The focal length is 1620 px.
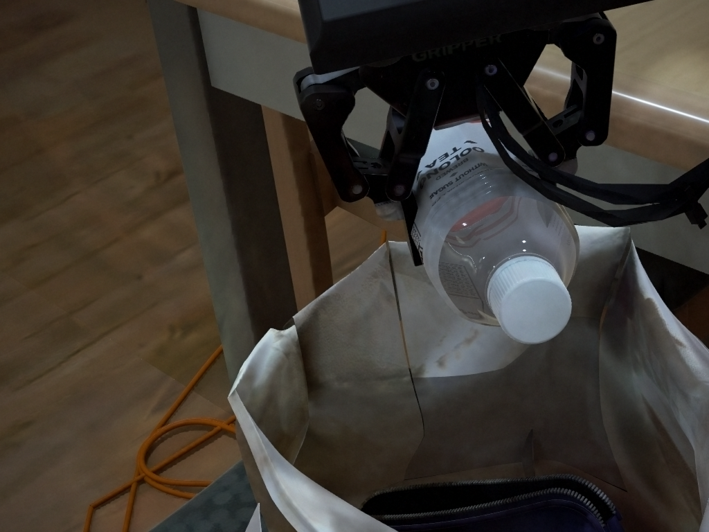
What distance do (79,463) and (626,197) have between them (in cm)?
135.4

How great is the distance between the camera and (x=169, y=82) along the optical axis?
1.226 m

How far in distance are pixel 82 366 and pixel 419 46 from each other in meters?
1.534

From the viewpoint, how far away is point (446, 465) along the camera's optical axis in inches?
39.28

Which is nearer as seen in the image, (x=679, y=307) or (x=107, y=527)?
(x=679, y=307)

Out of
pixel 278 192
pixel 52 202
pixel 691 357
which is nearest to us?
pixel 691 357

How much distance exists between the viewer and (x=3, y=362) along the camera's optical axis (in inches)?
82.76

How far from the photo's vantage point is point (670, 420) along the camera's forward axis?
86.4 cm

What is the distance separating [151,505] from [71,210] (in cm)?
71.9

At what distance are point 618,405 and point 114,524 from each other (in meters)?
1.019

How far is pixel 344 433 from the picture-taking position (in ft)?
2.990

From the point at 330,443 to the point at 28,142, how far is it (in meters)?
1.807

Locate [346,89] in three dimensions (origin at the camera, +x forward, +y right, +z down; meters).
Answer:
(0.701, -0.003, -0.076)

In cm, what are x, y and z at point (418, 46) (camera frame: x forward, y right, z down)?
(59.8, 2.4, -8.1)

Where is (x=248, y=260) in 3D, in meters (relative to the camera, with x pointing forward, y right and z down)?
(1.285, -0.084, -0.004)

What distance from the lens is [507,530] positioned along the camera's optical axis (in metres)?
0.822

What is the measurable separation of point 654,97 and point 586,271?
3.93 inches

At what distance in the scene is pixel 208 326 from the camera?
6.933 feet

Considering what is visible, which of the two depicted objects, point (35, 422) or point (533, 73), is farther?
point (35, 422)

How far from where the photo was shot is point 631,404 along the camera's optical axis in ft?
2.902

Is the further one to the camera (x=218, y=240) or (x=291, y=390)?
(x=218, y=240)

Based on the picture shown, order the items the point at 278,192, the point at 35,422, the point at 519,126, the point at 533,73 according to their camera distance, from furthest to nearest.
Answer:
the point at 35,422
the point at 278,192
the point at 533,73
the point at 519,126

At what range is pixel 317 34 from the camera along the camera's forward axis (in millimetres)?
590
